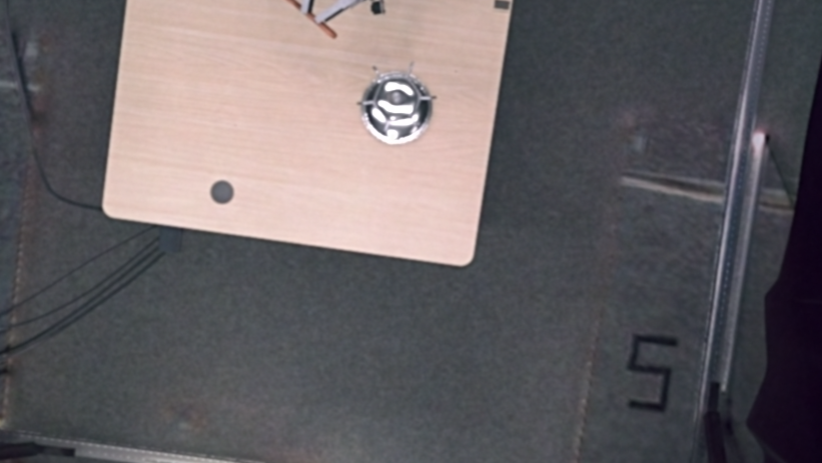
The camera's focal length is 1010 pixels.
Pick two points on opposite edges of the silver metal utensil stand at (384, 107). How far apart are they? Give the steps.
Physical size ~ 14.9 cm
Edge pixels: (363, 122), (423, 83)
Apparent size = sqrt((423 - 363)**2 + (122 - 83)**2) = 72 px
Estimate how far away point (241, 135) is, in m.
2.133
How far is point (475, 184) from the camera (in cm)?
212.8
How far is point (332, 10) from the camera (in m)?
1.837
